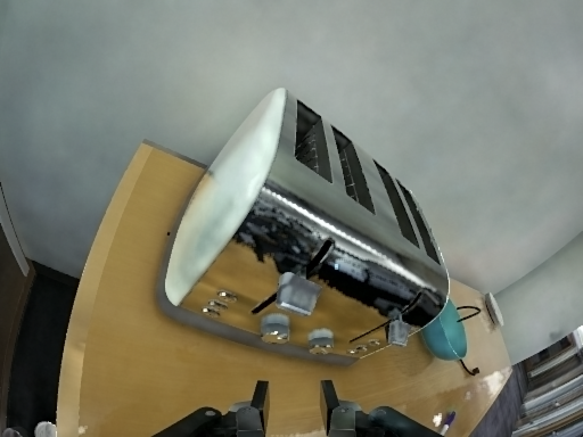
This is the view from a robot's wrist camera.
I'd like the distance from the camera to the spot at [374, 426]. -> Somewhere near 9 cm.
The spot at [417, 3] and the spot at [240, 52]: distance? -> 25 cm or so.
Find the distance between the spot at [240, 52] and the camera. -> 28 cm from the camera.
